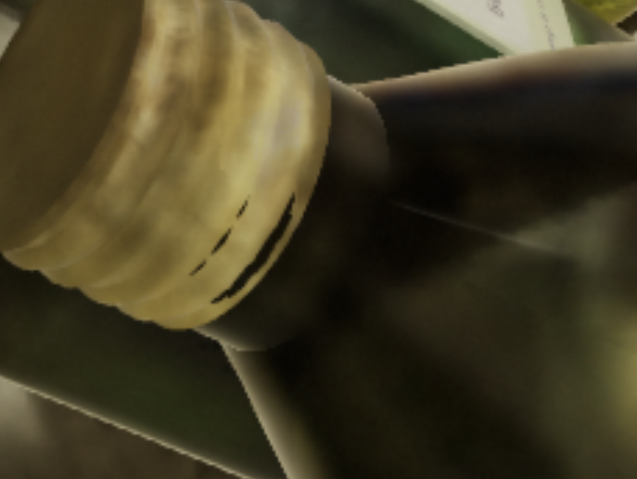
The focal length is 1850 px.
Query: How far from the camera would you say point (465, 374) is?
Result: approx. 19.9 centimeters
Query: camera to point (232, 388) distance pls
Result: approx. 31.3 centimeters
Query: Can you tell me which is farther away, point (121, 435) or point (401, 293)?
Result: point (121, 435)
Query: Which has the larger distance to the camera, point (9, 338) or point (301, 23)?
Result: point (301, 23)
Query: How far do you reckon point (121, 435) is from point (401, 293)?
Result: approx. 17.8 centimeters
Query: What distance separates point (543, 254) from the camera?
Result: approx. 19.9 centimeters
